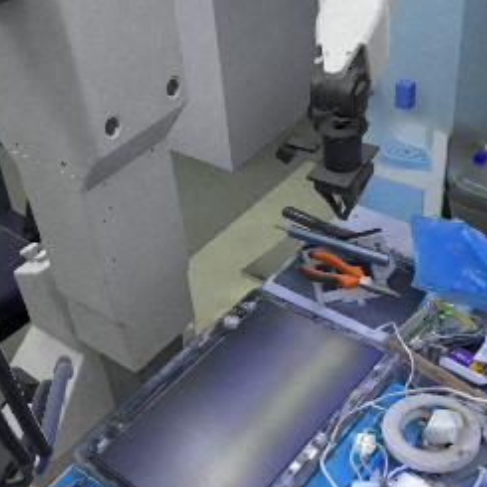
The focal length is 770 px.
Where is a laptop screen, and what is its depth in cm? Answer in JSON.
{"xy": [255, 450], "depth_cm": 97.5}
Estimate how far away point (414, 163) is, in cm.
190.5
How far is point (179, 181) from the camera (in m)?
2.885
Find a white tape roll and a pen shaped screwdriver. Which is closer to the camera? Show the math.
White tape roll: at (396, 416), depth: about 97.6 cm
Pen shaped screwdriver: at (382, 259), depth: about 119.0 cm
Compare the depths: 97.6 < 119.0
Answer: white tape roll
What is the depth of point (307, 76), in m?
3.057
